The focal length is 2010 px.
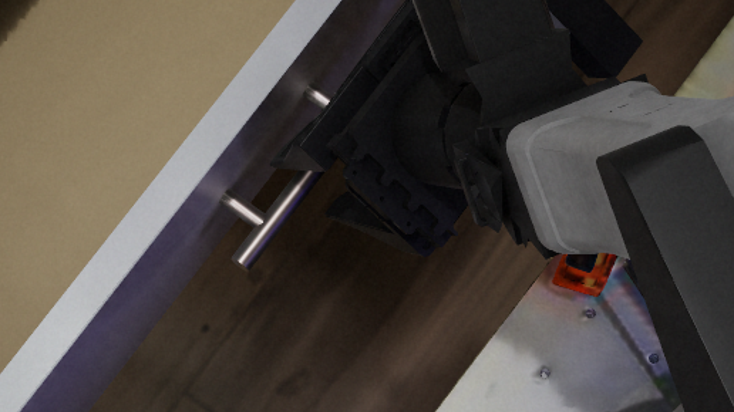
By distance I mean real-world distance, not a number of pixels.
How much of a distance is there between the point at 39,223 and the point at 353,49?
202 mm

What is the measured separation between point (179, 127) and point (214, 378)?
761 mm

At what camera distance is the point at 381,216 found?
1.018 m

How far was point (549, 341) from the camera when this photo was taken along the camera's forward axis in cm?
104.0

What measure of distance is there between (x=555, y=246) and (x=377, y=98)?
0.204m

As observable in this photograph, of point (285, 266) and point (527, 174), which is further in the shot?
point (285, 266)

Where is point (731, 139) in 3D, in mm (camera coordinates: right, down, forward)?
(118, -21, 652)

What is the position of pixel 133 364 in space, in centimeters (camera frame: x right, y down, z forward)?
(-21.8, 14.7, 186.8)

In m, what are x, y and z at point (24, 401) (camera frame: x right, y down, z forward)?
(-0.165, 0.094, 0.968)

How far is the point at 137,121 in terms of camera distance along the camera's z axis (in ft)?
3.724

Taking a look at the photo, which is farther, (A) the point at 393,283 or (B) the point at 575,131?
(A) the point at 393,283

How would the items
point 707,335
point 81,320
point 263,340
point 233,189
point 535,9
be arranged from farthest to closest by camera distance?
point 263,340 > point 233,189 > point 81,320 > point 535,9 > point 707,335

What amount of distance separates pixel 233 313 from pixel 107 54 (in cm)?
76.3

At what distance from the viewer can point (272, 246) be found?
1.902m

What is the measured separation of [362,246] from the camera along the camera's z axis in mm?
1905

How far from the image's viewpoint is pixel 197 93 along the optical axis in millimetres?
1141

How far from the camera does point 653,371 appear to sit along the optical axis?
103.8 centimetres

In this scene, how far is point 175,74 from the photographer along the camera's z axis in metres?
1.143

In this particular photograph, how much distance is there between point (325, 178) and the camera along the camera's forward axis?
1921 millimetres

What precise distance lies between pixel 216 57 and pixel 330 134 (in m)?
0.163

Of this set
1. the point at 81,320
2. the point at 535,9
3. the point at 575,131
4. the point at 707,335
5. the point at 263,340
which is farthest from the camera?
the point at 263,340

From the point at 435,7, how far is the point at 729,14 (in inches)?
44.59

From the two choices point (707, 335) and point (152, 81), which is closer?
point (707, 335)
